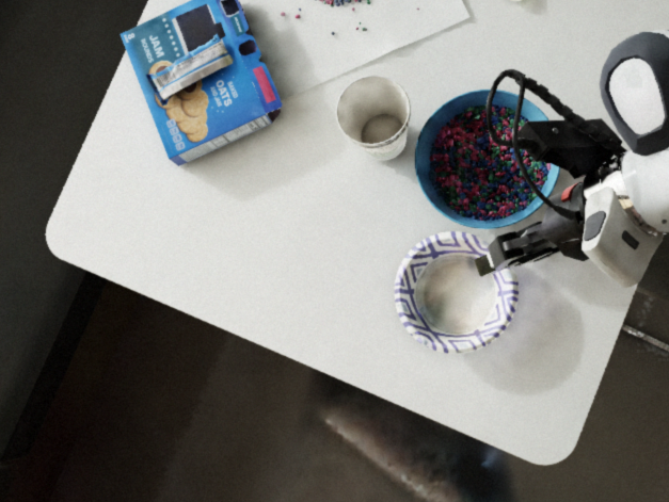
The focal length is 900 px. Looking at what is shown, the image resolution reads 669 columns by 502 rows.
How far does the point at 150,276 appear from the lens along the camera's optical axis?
3.976ft

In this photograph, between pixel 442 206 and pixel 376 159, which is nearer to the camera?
pixel 442 206

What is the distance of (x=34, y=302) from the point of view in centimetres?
151.5

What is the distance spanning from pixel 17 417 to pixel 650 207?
3.620ft

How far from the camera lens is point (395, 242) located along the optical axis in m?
1.163

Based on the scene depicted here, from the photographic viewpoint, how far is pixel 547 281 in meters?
1.123

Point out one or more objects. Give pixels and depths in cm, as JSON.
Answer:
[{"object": "blue snack box", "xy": [214, 122], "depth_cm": 118.9}, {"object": "silver blue wrapper", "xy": [202, 62], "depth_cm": 119.0}, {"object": "paper cup", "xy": [383, 104], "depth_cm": 115.0}, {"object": "white sheet", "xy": [396, 26], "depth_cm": 120.8}]

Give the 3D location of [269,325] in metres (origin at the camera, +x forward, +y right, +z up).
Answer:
(1.174, -0.085, -0.098)

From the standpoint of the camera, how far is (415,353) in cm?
113.6

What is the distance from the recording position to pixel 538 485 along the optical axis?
1.799 m

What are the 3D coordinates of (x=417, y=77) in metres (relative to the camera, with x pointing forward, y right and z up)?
(1.194, 0.111, 0.232)

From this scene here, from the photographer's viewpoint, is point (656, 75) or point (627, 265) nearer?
point (656, 75)

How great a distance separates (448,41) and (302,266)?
0.360 m

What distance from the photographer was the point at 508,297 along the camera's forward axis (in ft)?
3.594

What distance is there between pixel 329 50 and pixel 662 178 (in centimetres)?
55.0

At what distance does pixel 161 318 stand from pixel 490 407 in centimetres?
104.2

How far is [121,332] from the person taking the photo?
1.874 metres

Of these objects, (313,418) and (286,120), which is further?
(313,418)
